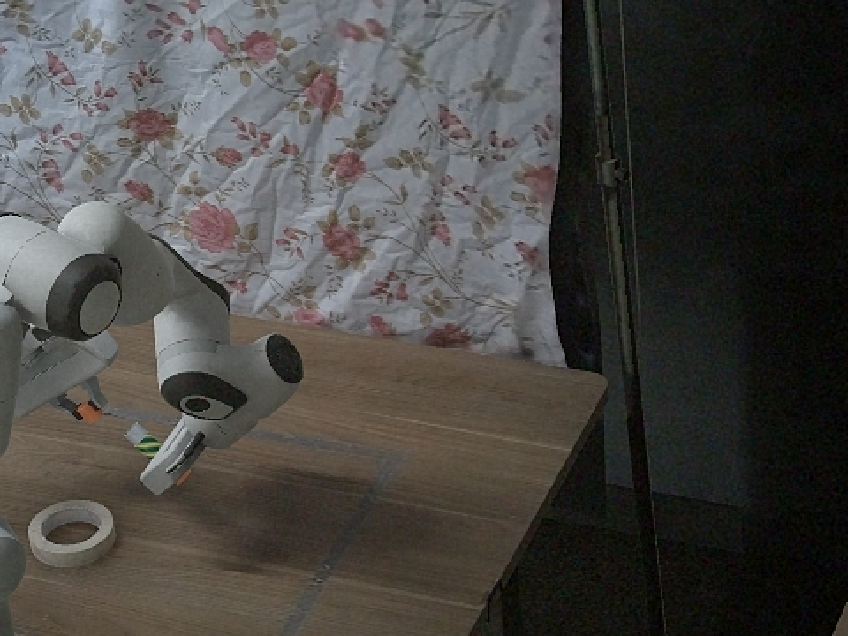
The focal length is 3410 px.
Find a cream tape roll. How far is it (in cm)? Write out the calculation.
Location: (75, 509)
Edges: (28, 533), (114, 533)
Size in pixels = 114 - 28 = 86 px
True size ~ 11.6 cm
Distance = focal length * true size / size in pixels = 3410 * 11.6 / 86 = 460.0 cm
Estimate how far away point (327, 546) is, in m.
4.476
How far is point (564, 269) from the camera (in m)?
4.750
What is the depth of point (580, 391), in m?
4.697
